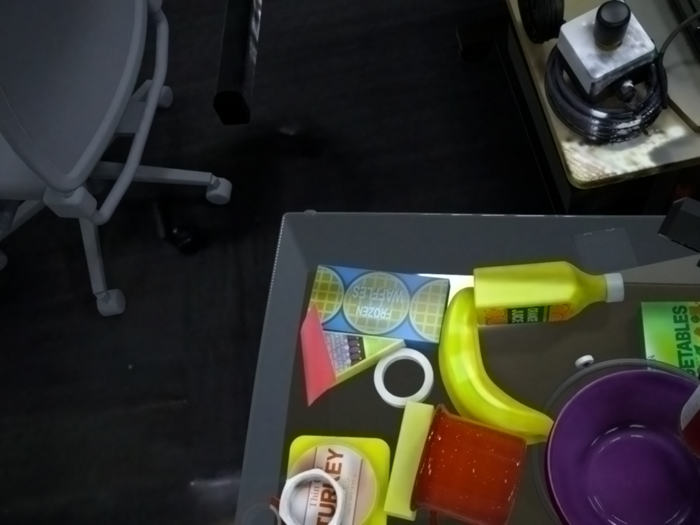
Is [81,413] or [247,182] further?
[247,182]

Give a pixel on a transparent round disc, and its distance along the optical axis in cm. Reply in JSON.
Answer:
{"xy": [656, 365], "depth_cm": 65.4}

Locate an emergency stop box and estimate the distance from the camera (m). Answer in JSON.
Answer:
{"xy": [624, 60], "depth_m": 0.801}

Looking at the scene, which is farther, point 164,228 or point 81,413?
point 164,228

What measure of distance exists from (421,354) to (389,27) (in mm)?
1521

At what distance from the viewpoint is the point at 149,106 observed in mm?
1586

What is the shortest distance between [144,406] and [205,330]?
0.217 meters

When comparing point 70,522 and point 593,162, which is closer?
point 593,162

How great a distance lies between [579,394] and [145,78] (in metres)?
1.809

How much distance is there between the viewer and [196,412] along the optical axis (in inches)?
65.34

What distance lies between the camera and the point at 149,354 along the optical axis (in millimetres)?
1742

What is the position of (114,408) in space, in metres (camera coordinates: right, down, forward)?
(-0.536, 0.331, 1.699)

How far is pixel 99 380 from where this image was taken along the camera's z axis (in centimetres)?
173.6

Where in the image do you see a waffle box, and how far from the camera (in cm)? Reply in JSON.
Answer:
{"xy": [362, 290], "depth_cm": 74.1}

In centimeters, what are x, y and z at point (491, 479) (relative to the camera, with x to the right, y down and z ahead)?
(11.0, 16.9, 58.4)

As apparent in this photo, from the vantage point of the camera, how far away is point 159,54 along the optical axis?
1.641 m

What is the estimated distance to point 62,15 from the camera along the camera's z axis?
1.251 m

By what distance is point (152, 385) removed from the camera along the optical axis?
1707 millimetres

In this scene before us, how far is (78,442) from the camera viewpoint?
1678 millimetres

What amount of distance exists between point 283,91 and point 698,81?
1.316m

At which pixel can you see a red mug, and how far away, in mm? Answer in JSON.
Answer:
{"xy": [473, 476], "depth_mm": 587}

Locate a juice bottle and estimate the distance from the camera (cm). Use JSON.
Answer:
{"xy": [554, 281], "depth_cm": 67.9}
